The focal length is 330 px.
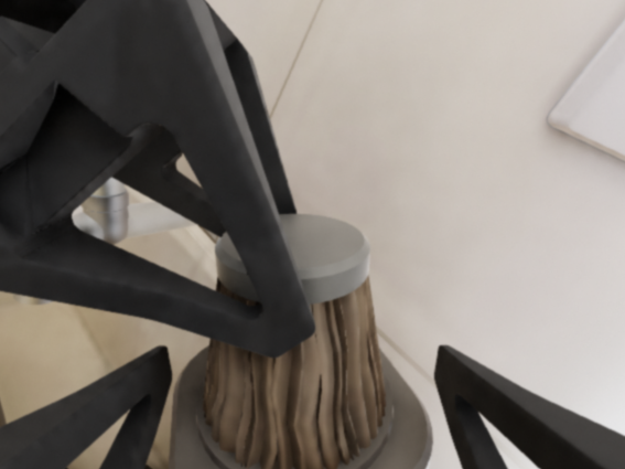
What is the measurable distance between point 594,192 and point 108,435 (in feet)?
1.742

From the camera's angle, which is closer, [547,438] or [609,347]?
[547,438]

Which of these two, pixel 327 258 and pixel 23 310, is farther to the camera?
pixel 23 310

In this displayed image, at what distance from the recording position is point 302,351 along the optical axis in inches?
3.47

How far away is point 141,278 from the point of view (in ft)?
0.229

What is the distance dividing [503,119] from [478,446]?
167 mm

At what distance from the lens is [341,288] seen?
0.289ft

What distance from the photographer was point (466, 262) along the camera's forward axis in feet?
0.683

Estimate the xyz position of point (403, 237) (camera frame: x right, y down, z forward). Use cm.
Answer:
(6.2, 0.2, 22.8)

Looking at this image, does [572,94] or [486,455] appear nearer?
[486,455]

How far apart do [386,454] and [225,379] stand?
56 millimetres

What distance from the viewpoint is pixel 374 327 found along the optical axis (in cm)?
10.9

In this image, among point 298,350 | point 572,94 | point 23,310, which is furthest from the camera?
point 23,310

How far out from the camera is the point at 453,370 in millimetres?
100

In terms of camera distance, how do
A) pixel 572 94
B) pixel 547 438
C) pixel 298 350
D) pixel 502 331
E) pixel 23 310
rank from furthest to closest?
1. pixel 23 310
2. pixel 502 331
3. pixel 572 94
4. pixel 298 350
5. pixel 547 438

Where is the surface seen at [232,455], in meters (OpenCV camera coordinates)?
(-0.025, 0.067, 0.101)

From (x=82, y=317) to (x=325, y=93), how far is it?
50.0 cm

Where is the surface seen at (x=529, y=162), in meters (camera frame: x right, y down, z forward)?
(0.118, -0.039, 0.185)

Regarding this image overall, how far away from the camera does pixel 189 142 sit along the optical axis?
5.2 cm

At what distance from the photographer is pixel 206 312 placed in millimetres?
75

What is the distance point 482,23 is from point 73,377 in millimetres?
575

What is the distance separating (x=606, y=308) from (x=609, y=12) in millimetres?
143

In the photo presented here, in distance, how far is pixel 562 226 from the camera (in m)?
0.180
